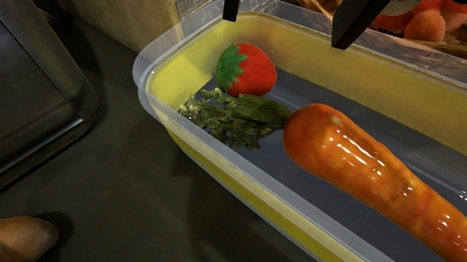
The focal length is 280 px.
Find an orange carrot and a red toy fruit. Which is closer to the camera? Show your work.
Orange carrot: pixel (444, 231), depth: about 12.9 cm
Red toy fruit: pixel (260, 78), depth: about 19.5 cm
Compare the depths: 12.9 < 19.5
Answer: orange carrot
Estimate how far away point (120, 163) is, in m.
0.202
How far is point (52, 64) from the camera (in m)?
0.173
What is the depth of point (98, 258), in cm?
16.1
